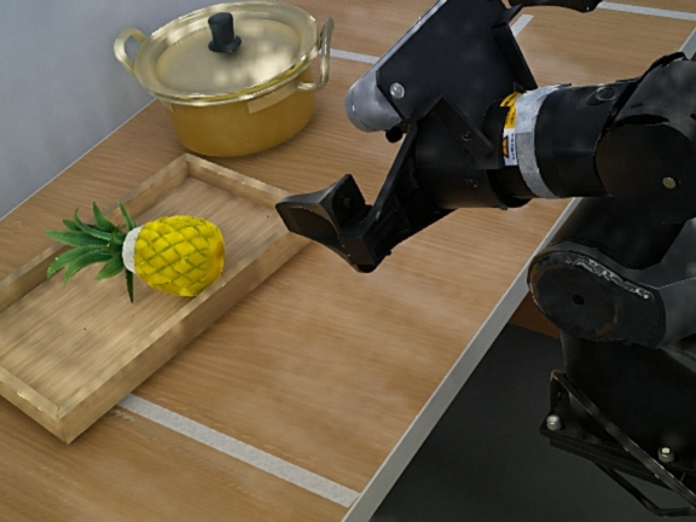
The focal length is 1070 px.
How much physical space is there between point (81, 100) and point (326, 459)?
0.460 m

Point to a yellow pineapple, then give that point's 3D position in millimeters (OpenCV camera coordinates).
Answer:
(175,253), at (-121, -6, 754)

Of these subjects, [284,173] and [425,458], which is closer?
[284,173]

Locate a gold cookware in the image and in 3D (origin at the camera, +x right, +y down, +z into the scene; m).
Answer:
(283, 32), at (-0.057, -0.204, 0.951)

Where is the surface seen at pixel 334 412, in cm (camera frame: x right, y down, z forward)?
(-0.9, 9.9, 69.5)

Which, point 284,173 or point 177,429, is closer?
point 177,429

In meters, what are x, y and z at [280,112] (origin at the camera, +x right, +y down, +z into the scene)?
(-0.058, -0.127, 0.920)

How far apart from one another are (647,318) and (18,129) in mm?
591

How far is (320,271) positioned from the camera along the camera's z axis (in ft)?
2.639

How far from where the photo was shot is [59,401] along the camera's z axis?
28.75 inches

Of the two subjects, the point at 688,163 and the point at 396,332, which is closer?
the point at 688,163

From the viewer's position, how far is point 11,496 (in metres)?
0.684

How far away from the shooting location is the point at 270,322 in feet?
2.527

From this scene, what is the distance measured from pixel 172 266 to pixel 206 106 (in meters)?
0.196

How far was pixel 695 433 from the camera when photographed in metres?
0.594

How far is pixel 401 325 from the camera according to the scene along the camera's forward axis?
74.6 centimetres

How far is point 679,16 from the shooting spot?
1.003 meters

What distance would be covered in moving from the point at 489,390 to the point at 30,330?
100.3cm

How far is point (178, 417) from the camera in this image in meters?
0.712
